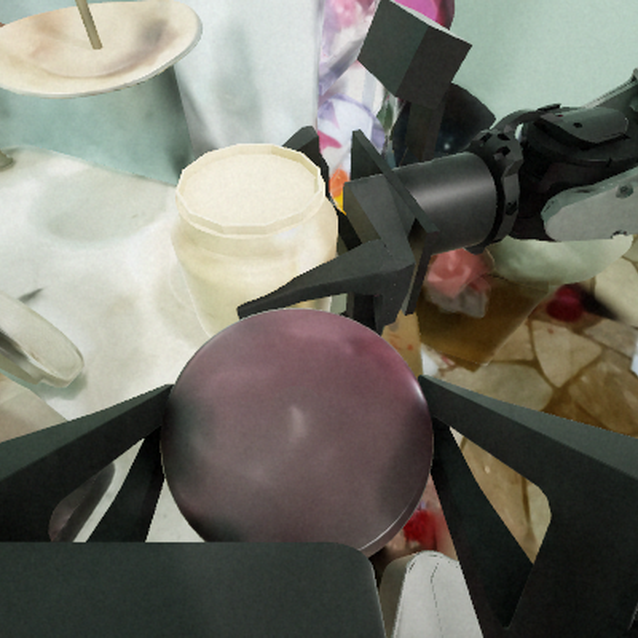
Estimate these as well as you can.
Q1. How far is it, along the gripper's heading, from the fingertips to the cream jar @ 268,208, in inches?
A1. 3 inches

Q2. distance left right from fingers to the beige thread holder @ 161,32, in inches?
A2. Left 3 inches

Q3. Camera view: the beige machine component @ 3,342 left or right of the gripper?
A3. Left

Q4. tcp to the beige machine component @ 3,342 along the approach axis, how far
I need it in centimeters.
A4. 5 centimeters

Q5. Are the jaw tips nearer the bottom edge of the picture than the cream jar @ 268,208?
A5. Yes

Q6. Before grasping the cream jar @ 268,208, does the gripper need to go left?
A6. Yes

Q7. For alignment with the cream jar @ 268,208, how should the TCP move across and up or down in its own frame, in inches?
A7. Left 1 inch, then up 2 inches

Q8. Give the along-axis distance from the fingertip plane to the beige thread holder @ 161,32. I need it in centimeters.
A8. 18 centimeters

